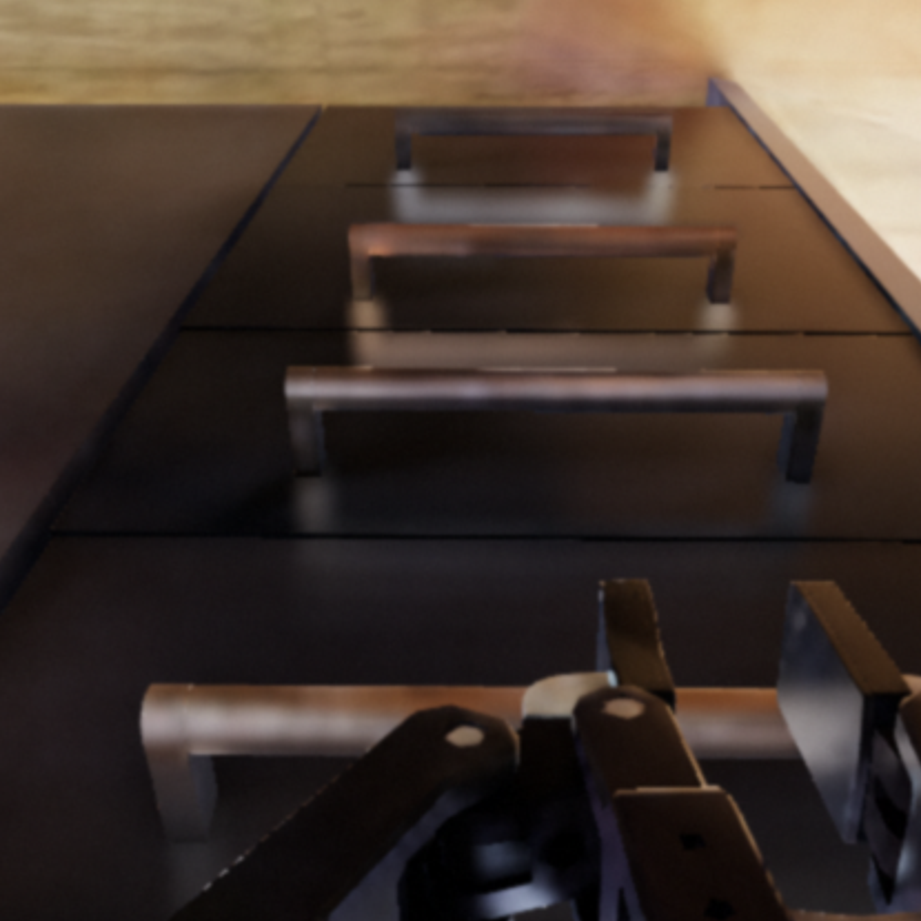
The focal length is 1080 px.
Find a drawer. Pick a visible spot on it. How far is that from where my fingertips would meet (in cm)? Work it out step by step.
Where the fingertips would meet: pixel (712, 636), depth: about 17.1 cm
Drawer: pixel (513, 280), depth: about 51.0 cm
Ahead = object depth - fingertip depth = 51.0 - 17.1 = 33.9 cm
Right of the fingertips: about -2.3 cm
Down from the fingertips: about -13.9 cm
Total distance = sqrt(ahead^2 + right^2 + down^2) = sqrt(33.9^2 + (-2.3)^2 + (-13.9)^2) = 36.7 cm
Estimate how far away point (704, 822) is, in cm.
9.8
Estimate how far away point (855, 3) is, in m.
0.889
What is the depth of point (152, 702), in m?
0.213
